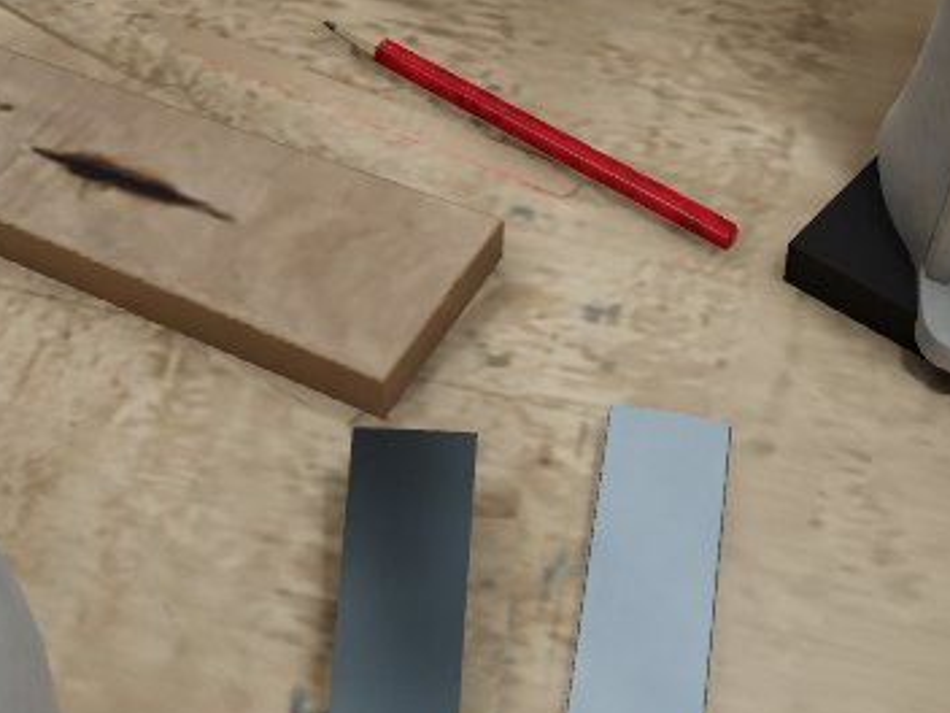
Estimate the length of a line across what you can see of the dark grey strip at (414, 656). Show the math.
True size ~ 3.4 cm
Endpoints: (334, 652), (460, 659)
Size in the image = sqrt((460 - 334)**2 + (659 - 652)**2) = 126 px
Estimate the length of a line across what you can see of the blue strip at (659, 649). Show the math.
True size ~ 3.6 cm
Endpoints: (578, 642), (709, 654)
Size in the image = sqrt((709 - 578)**2 + (654 - 642)**2) = 132 px
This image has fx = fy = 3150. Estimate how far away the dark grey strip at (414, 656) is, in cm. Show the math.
Depth = focal length * true size / size in the image = 3150 * 3.4 / 126 = 85.0 cm
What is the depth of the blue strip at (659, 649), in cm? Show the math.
Depth = focal length * true size / size in the image = 3150 * 3.6 / 132 = 85.9 cm
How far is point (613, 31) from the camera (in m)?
1.041
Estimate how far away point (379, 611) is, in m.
0.851
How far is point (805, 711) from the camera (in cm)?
85.9
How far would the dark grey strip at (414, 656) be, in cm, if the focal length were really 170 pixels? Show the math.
Depth = focal length * true size / size in the image = 170 * 3.4 / 126 = 4.6 cm
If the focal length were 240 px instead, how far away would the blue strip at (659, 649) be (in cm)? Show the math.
Depth = focal length * true size / size in the image = 240 * 3.6 / 132 = 6.5 cm
